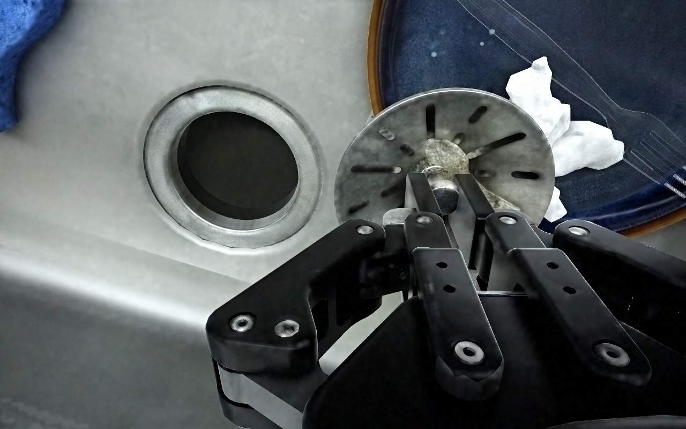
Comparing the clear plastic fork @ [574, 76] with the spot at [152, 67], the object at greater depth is the spot at [152, 67].
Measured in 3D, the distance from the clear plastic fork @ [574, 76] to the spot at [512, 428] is nineteen centimetres.
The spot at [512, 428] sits seven centimetres from the camera.
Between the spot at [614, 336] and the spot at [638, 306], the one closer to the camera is the spot at [614, 336].
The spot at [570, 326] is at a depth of eight centimetres.
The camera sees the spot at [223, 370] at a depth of nine centimetres.
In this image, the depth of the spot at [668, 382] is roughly eight centimetres.
